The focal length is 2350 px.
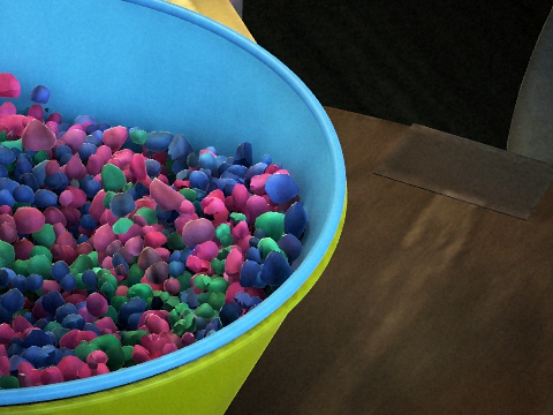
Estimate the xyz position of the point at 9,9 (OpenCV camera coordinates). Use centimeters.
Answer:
(-7.0, -5.2, 62.0)

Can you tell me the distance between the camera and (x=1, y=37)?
2.039 feet

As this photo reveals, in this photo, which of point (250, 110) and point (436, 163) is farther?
point (436, 163)

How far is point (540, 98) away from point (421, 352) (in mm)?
1212

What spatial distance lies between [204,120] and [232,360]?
0.109 meters

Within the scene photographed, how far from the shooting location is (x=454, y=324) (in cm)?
62.1

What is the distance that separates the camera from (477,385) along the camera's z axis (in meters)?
0.601

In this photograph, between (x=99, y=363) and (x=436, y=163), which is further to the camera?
(x=436, y=163)

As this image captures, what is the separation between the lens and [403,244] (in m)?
0.649

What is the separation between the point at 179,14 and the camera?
23.92 inches

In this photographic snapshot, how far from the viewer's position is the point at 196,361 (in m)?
0.497

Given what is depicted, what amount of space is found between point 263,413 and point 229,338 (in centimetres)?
9.1

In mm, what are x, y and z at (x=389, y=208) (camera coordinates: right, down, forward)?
(32, 0, 663)

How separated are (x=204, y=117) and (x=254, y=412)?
0.256 ft

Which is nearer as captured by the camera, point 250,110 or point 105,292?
point 105,292

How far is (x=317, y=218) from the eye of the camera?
1.817 ft

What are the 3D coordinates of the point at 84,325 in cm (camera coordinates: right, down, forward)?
(-4.4, 2.7, 53.9)

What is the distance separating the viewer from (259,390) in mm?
595

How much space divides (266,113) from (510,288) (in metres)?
0.091

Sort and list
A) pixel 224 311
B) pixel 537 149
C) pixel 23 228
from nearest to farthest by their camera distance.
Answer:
pixel 224 311
pixel 23 228
pixel 537 149

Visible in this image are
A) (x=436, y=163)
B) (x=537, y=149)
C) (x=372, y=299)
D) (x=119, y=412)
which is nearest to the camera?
(x=119, y=412)

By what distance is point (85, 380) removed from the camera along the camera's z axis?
19.07 inches

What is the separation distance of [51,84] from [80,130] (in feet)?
0.058
